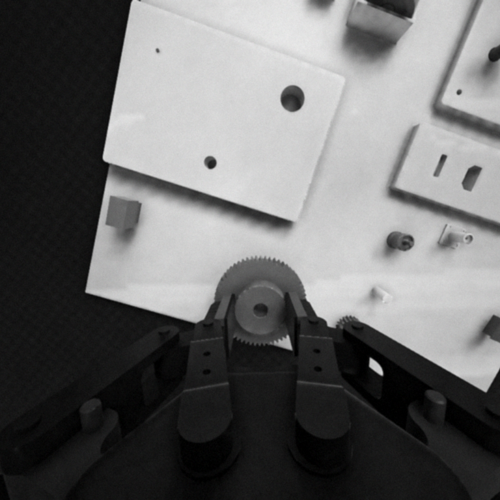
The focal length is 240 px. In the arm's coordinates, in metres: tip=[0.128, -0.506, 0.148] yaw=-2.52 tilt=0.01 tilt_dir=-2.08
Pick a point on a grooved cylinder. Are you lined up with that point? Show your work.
Grooved cylinder: at (397, 243)
Where the gripper would land: (259, 282)
Gap right in the picture ~ 0.109 m
Gap up in the picture ~ 0.034 m
Picture right, in the arm's axes = (cos(yaw), sin(yaw)) = (cos(-2.52), sin(-2.52)) = (-0.813, -0.582)
Picture up, in the arm's axes = (-sin(yaw), cos(yaw)) = (0.582, -0.813)
Move = gap right * picture right + gap up * picture up = 0.109 * (-0.813, -0.582) + 0.034 * (0.582, -0.813) = (-0.069, -0.091) m
New position = tip + move = (0.128, -0.506) + (-0.069, -0.091) = (0.059, -0.597) m
Length of the move = sqrt((-0.069)**2 + (-0.091)**2) = 0.114 m
Lined up (within 0.02 m)? 0.114 >= 0.02, so no
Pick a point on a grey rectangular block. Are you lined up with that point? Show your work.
Grey rectangular block: at (118, 215)
Where the gripper would land: (259, 282)
Gap right in the picture ~ -0.098 m
Gap up in the picture ~ 0.062 m
Picture right, in the arm's axes = (cos(yaw), sin(yaw)) = (cos(-2.52), sin(-2.52)) = (-0.813, -0.582)
Picture up, in the arm's axes = (-sin(yaw), cos(yaw)) = (0.582, -0.813)
Move = gap right * picture right + gap up * picture up = -0.098 * (-0.813, -0.582) + 0.062 * (0.582, -0.813) = (0.116, 0.007) m
New position = tip + move = (0.128, -0.506) + (0.116, 0.007) = (0.244, -0.499) m
Length of the move = sqrt(0.116**2 + 0.007**2) = 0.116 m
Lined up (within 0.02 m)? 0.116 >= 0.02, so no
